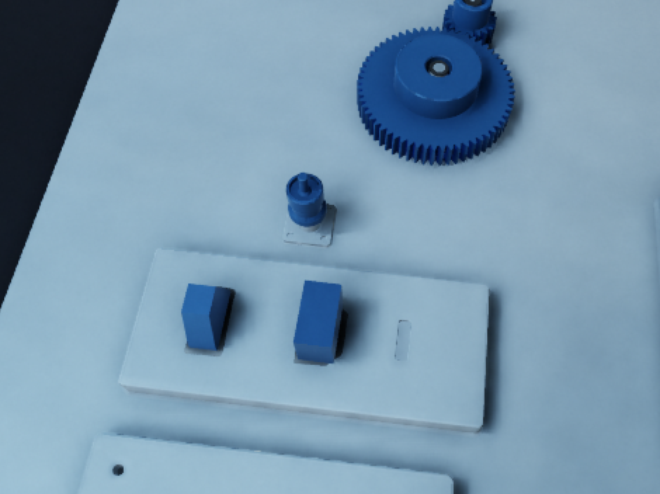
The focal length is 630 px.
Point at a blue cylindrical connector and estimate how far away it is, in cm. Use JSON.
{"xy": [302, 205], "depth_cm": 21.0}
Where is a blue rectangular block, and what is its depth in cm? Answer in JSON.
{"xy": [312, 312], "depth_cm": 19.3}
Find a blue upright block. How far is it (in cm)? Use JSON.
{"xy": [207, 319], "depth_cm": 19.3}
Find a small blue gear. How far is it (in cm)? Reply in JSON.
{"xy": [483, 23], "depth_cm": 25.9}
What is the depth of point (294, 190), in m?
0.213
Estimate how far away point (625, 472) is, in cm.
20.1
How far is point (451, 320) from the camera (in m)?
0.211
